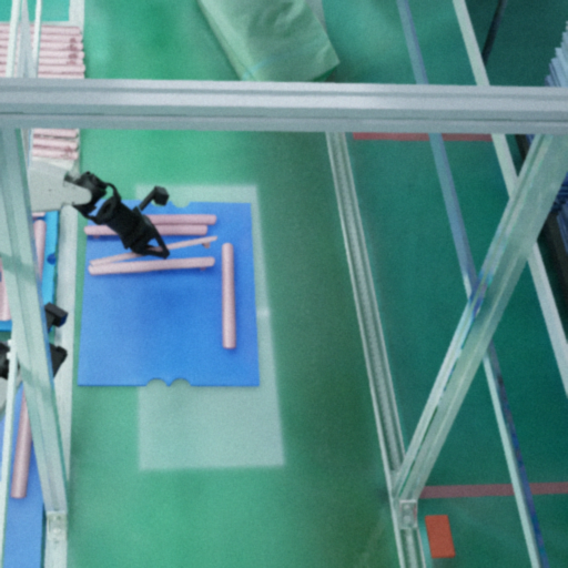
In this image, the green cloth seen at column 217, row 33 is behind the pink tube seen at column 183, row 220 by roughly 0.38 m.
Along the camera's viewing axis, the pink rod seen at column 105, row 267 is 2.29 m out.
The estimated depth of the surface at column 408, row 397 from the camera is 2.19 m.
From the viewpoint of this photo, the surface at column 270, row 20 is 2.78 m away.
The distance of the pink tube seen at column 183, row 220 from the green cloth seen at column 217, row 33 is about 0.64 m.
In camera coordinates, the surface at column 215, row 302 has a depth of 2.28 m.
